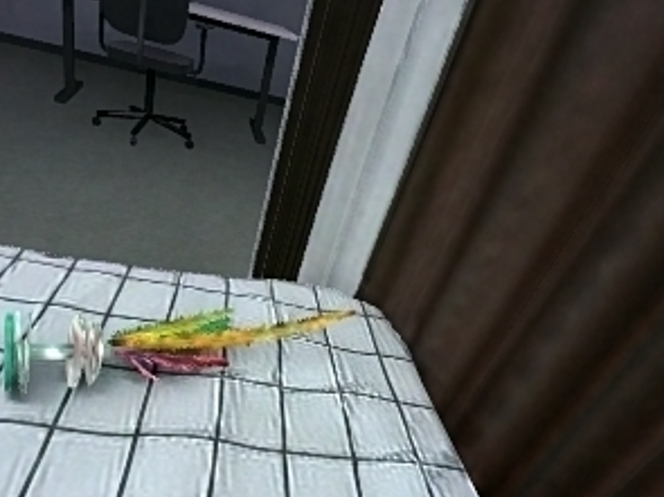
Estimate depth: pixel 109,266.
Answer:
324 mm
How far apart are the colourful feather shuttlecock at 82,331 and pixel 363,205 in real space, point to point?
Answer:
237 mm
Checking: how far is the colourful feather shuttlecock at 82,331 from my camera right now?
Answer:
208 mm
Please compute the straight-line distance between pixel 422,412 and pixel 500,226.
Answer:
118 mm
